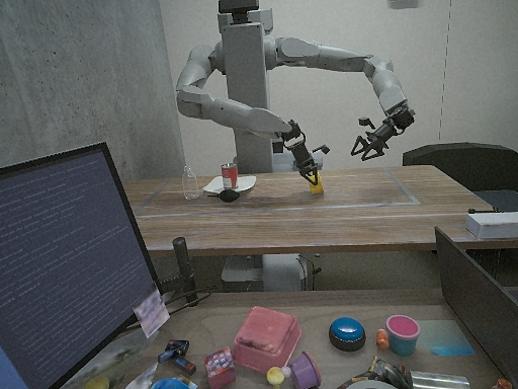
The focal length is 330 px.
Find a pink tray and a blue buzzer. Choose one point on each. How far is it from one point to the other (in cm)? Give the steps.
Pink tray: pixel (259, 329), depth ≈ 77.1 cm
Blue buzzer: pixel (348, 335), depth ≈ 75.1 cm
Difference across the image ≈ 20.1 cm
Depth difference = 77.1 − 75.1 = 2.0 cm
Straight-line distance = √(difference across the image² + depth difference²) = √(20.1² + 2.0²) = 20.2 cm
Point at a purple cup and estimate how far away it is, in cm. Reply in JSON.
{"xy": [304, 373], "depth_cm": 64.8}
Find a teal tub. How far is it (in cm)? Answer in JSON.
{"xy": [409, 331], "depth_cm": 71.8}
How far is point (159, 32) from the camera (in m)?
2.194
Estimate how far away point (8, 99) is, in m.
1.006
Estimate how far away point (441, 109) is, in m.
2.324
